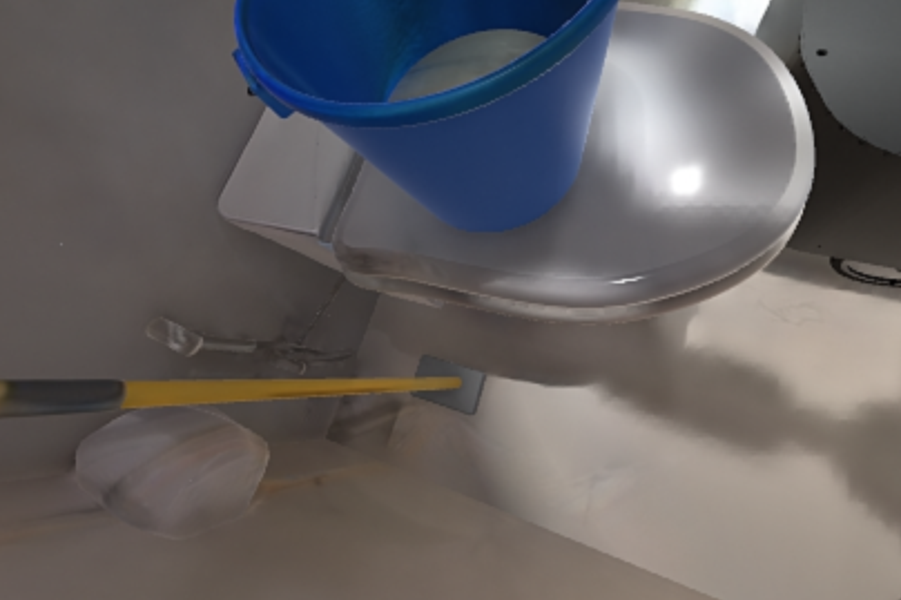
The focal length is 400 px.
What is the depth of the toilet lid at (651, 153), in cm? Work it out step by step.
Real size ≈ 44.4 cm
Opposite edges: (439, 285), (787, 69)
Size in pixels = √((787 − 439)² + (285 − 69)²) = 410 px
Depth = focal length × real size / size in pixels = 400 × 44.4 / 410 = 43.3 cm
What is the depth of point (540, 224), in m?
0.428
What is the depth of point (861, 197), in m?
0.521
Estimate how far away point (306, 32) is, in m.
0.320
